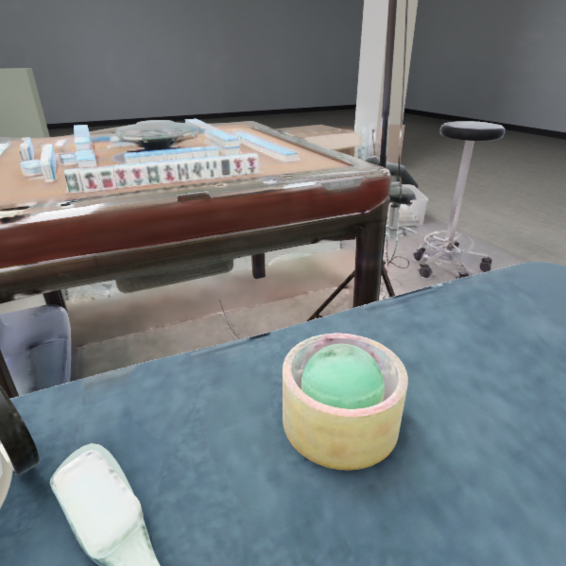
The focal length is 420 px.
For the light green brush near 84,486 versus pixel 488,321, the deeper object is pixel 488,321.
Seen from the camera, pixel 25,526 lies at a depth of 248 mm.
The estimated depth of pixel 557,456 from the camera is 291 mm.
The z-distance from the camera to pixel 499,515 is 254 mm.
